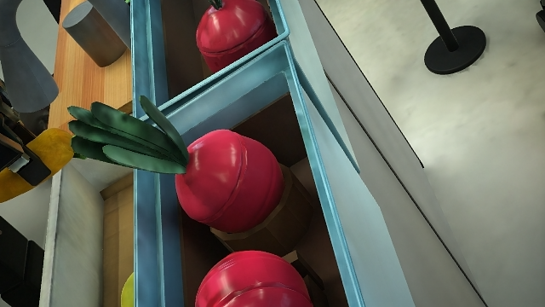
Find the depth of point (446,245).
Answer: roughly 107.8 cm
As seen in the photo, which lies farther from the camera: point (433,64) or the red radish at (226,197)?
Answer: point (433,64)
I need to know which of point (468,43) and point (543,136) is farther from the camera.
Answer: point (468,43)
Work out how far point (96,305) is from the camera's viewpoint.
Answer: roughly 78.5 cm
I'm wondering how far point (543,136) is from the red radish at (226,197).
Answer: roughly 102.4 cm
Guess how far point (234,271) is from the lens.
Answer: roughly 34.0 cm
How much distance lies between point (468,43) and point (96,305), point to point?
Answer: roughly 98.3 cm
